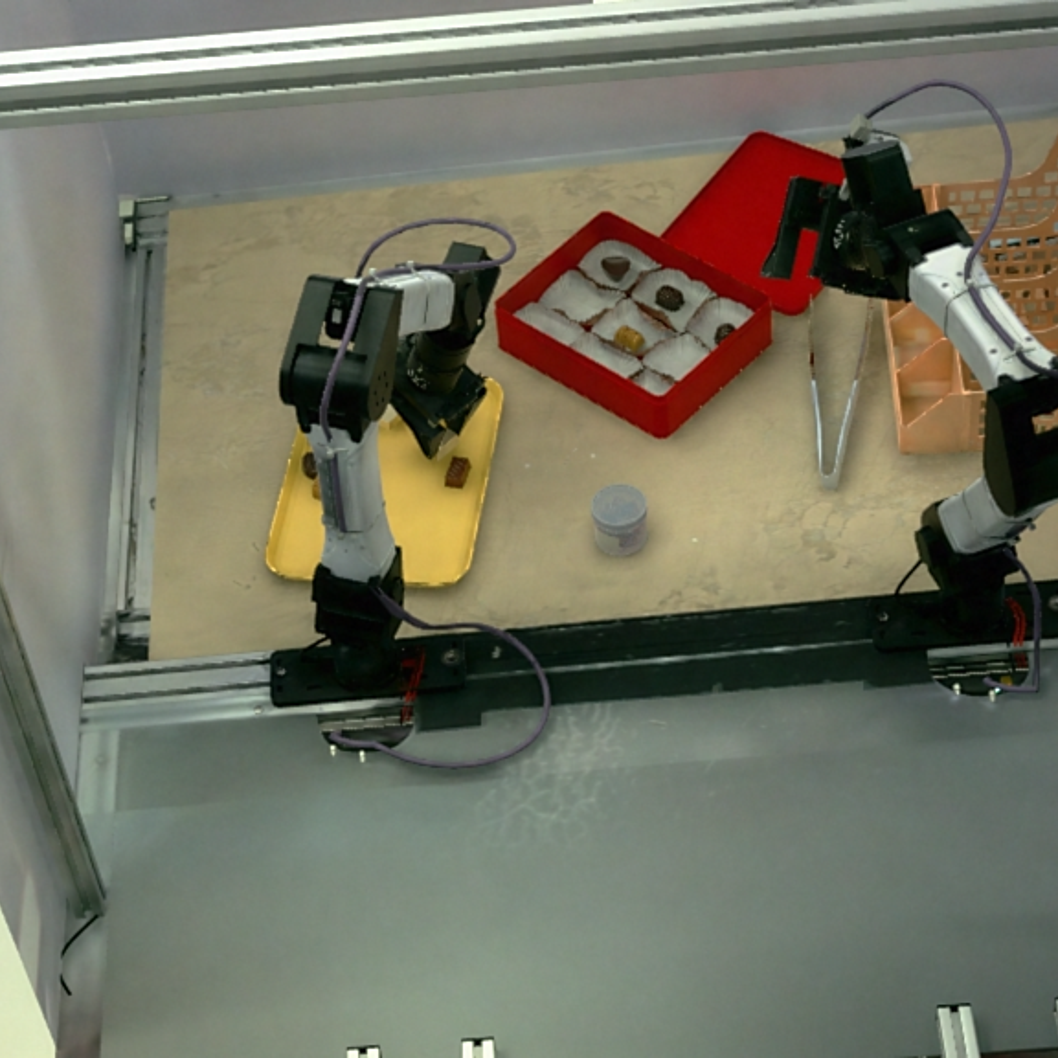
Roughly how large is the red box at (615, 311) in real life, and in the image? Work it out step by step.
Real size ≈ 26.4 cm
Edges: (536, 266), (732, 378)
Size in the image = √((732 − 536)² + (378 − 266)²) = 226 px
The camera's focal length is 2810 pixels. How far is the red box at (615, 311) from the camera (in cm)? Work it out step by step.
Distance = focal length × real size ÷ size in the image = 2810 × 26.4 ÷ 226 = 328.2 cm
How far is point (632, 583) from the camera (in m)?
2.906
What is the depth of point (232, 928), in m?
2.672
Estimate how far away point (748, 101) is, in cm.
332.9
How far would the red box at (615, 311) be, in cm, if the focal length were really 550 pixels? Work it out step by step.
Distance = focal length × real size ÷ size in the image = 550 × 26.4 ÷ 226 = 64.2 cm
